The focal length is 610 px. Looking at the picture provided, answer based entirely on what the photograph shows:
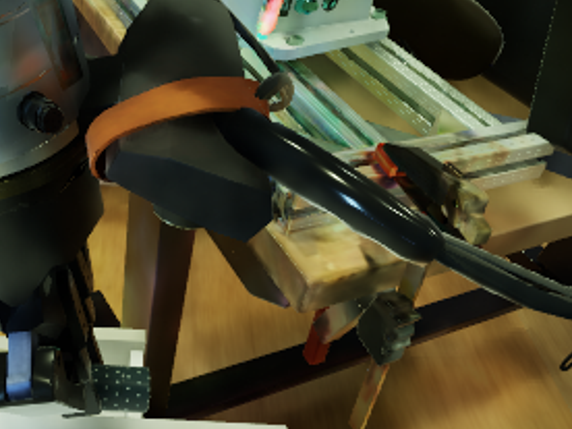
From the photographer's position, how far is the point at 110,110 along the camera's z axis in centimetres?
19.4

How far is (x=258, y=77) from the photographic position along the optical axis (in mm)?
605

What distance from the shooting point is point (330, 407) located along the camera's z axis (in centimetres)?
128.7

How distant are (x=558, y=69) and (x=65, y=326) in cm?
44.8

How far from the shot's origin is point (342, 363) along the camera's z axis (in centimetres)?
119.3

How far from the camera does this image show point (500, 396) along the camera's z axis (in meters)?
1.426

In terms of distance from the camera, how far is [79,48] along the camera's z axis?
0.202 m

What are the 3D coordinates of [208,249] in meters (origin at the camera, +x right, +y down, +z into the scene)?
(-0.208, 0.094, 1.580)

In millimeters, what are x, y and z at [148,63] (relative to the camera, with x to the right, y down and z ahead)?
(-50, -54, 219)

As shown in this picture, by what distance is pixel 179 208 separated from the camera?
18.4 centimetres

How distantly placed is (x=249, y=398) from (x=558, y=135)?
0.731 metres

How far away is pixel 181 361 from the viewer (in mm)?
1281

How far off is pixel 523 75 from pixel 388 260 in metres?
0.333

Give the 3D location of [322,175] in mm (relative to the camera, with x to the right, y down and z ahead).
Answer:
(8, -10, 164)

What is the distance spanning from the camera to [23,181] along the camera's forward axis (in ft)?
0.623
